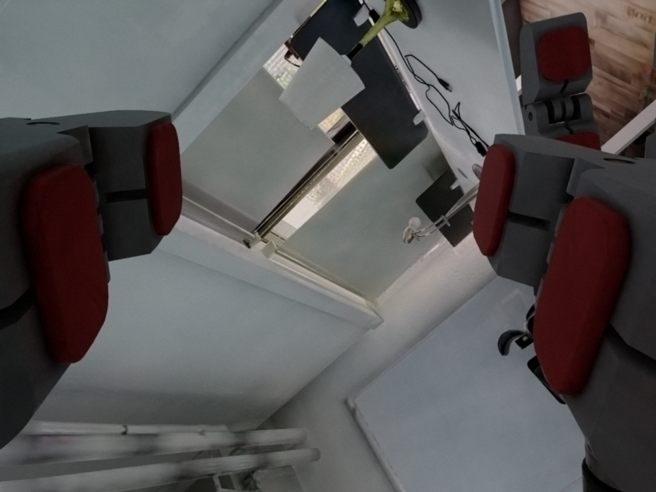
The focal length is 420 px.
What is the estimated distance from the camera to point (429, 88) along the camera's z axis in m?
1.357

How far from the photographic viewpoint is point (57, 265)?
0.198 ft

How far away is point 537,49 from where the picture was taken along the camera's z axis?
0.870 ft

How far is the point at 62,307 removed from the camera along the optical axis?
2.44 inches

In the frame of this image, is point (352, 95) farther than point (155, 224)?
Yes

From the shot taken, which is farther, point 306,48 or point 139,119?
point 306,48

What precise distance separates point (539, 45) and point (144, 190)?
0.262 meters

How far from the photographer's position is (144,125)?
0.107 meters

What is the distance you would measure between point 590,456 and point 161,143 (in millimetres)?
331

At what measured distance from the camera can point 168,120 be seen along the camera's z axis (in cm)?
13.2

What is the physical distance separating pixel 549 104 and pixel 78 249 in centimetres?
29.9

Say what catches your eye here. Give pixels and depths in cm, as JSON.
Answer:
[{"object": "table lamp", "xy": [336, 75], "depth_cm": 98.0}, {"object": "silver desk lamp", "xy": [408, 238], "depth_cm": 182.5}]

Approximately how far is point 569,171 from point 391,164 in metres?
1.809

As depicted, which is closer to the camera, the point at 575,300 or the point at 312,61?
the point at 575,300

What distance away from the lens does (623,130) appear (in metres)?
1.593

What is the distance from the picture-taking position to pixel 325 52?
0.974m

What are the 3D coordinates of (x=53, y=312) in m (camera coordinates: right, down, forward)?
(-0.040, 0.010, 0.061)

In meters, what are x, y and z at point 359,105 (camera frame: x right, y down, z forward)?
(0.113, -0.514, 1.521)
